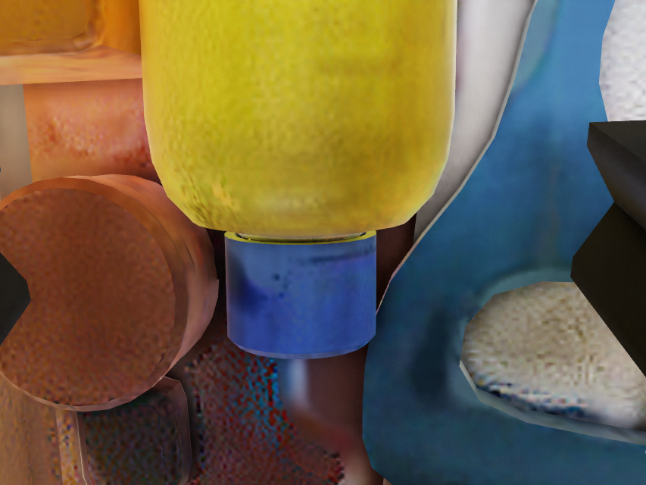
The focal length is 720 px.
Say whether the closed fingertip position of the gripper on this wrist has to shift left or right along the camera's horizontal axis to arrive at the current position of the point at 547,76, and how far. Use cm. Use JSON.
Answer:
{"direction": "right", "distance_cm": 4.6}

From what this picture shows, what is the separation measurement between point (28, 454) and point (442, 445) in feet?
0.375

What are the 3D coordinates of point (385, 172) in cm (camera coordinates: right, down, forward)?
(1.0, -1.1, 11.4)

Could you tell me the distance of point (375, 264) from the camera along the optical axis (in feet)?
0.453

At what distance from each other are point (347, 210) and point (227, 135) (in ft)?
0.074

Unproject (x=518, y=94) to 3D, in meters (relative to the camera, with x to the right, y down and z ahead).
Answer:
(0.037, -0.028, 0.137)

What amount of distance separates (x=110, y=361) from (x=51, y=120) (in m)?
0.063

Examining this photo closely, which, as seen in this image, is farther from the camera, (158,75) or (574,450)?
(574,450)

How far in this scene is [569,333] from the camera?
0.150 metres

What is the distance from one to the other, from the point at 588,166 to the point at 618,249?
0.178 feet

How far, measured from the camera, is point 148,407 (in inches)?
6.54

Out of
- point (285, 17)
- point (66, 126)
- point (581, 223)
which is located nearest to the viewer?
point (285, 17)

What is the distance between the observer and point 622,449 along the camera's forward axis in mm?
143

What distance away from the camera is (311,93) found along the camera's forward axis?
0.107 m

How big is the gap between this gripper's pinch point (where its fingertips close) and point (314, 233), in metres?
0.019

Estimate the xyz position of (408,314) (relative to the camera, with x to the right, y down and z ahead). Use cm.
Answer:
(1.7, 1.5, 14.6)

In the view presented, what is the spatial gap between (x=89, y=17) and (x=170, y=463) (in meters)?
0.102

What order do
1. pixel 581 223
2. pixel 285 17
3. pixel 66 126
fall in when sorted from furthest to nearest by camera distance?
pixel 66 126, pixel 581 223, pixel 285 17

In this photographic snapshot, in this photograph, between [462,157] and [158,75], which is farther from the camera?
[462,157]

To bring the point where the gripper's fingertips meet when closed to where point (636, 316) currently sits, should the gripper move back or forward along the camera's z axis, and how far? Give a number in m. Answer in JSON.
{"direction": "back", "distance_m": 0.023}

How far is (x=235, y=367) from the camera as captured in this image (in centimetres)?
17.6

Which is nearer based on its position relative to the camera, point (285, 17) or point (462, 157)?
point (285, 17)

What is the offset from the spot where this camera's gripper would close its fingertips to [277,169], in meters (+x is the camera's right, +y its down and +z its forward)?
(-0.003, -0.003, 0.009)

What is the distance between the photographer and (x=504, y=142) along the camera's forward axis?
0.454ft

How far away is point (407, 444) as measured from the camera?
0.491 ft

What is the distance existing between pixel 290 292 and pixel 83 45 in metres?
0.054

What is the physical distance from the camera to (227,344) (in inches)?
6.90
